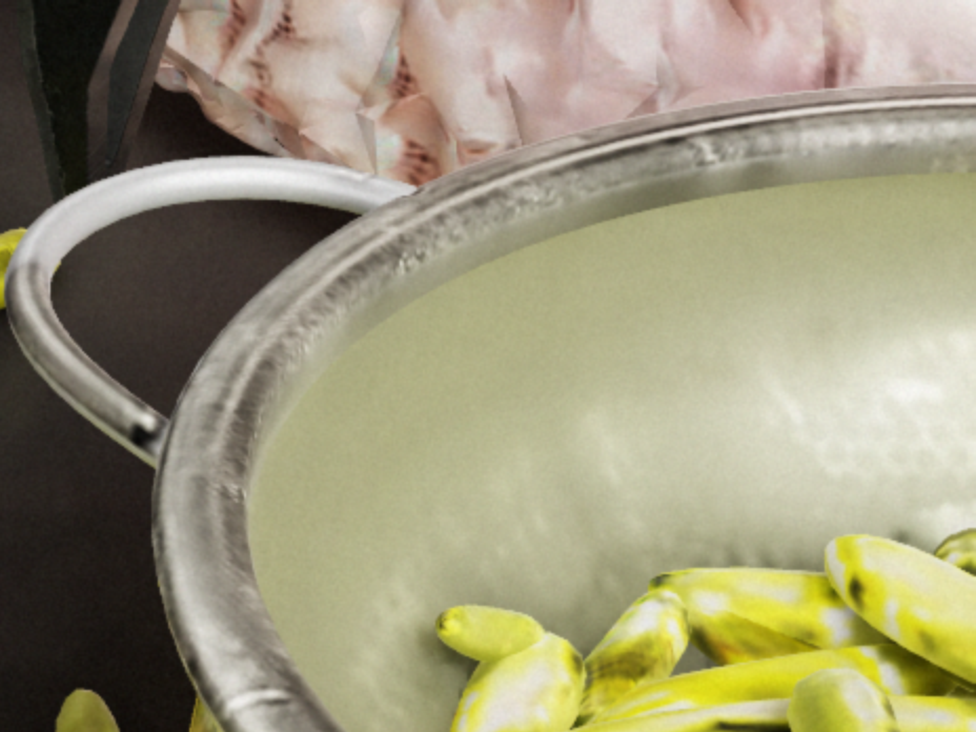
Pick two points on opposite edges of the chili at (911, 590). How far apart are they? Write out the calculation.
True span ≈ 1.2 cm
Endpoints: (889, 636), (930, 555)
Span in pixels = √((930 - 889)² + (636 - 555)²) = 91 px
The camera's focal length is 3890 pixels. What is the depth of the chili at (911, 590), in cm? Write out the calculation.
Depth = focal length · true span / span in pixels = 3890 · 1.2 / 91 = 51.3 cm
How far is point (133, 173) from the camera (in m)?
0.49
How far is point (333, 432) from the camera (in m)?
0.48
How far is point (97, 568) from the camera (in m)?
0.57
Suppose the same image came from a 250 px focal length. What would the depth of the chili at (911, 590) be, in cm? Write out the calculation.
Depth = focal length · true span / span in pixels = 250 · 1.2 / 91 = 3.3 cm
